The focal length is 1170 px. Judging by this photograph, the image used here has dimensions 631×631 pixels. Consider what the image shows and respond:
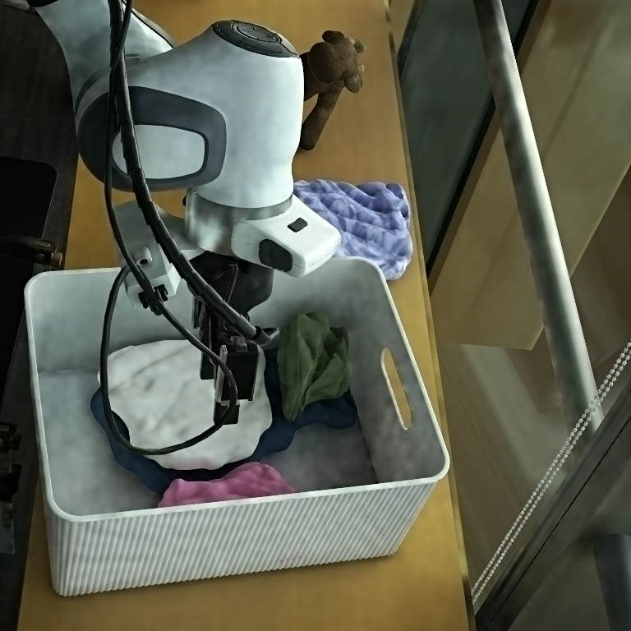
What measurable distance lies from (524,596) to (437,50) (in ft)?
3.268

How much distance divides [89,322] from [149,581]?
28.3 cm

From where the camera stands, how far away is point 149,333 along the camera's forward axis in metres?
1.290

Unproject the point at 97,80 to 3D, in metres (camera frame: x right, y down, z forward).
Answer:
(-0.167, -0.179, 0.897)

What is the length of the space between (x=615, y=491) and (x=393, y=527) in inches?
9.72

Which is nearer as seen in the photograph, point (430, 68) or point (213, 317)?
point (213, 317)

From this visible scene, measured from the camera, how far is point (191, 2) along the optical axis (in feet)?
5.891

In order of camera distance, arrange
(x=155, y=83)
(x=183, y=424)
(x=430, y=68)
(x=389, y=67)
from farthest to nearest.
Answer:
(x=430, y=68), (x=389, y=67), (x=183, y=424), (x=155, y=83)

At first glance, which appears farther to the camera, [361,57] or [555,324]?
[361,57]

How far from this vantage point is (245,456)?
121.3 centimetres

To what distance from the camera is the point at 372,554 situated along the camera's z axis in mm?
1221

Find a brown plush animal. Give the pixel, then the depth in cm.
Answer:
(325,81), 147.0 cm

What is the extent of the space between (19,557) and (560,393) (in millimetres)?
1112

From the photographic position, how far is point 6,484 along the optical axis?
1233 millimetres

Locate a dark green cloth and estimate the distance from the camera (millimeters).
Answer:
[318,354], 1256 millimeters

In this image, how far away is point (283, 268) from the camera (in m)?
0.946

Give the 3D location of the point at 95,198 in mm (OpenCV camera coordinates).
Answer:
(-279, -148, 1488)

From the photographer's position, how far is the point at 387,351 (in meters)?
1.418

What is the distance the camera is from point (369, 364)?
4.287 ft
